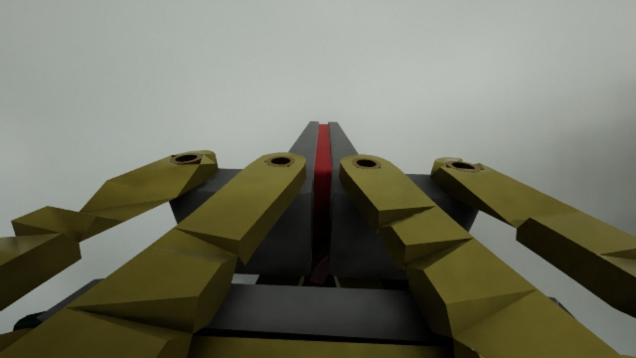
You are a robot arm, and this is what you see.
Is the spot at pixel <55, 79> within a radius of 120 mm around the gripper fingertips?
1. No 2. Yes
1. No
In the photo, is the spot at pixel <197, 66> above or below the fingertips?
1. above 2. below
1. above
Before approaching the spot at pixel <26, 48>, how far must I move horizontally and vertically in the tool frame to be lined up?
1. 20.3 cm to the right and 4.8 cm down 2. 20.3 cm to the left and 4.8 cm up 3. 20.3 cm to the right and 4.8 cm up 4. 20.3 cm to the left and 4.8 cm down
2. 20.3 cm to the left and 4.8 cm up
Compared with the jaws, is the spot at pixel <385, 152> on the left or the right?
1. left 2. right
2. right
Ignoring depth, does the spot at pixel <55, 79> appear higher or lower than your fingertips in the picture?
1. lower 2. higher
2. higher
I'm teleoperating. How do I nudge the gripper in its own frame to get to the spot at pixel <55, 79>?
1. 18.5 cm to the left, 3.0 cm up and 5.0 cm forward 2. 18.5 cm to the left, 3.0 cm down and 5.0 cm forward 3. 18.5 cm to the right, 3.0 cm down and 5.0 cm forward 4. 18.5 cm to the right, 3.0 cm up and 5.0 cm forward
1. 18.5 cm to the left, 3.0 cm up and 5.0 cm forward
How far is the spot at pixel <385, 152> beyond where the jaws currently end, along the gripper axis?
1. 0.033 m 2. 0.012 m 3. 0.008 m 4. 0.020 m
1. 0.033 m
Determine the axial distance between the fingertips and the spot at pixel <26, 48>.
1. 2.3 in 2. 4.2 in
1. 2.3 in
